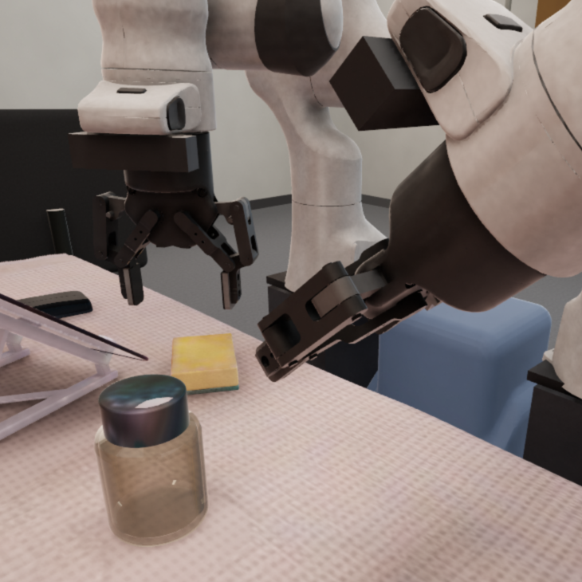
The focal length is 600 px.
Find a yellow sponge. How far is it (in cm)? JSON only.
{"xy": [209, 358], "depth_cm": 67.9}
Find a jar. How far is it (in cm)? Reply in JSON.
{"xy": [163, 511], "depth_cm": 43.6}
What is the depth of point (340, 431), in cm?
60.3
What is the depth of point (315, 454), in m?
0.565
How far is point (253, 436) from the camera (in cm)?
59.0
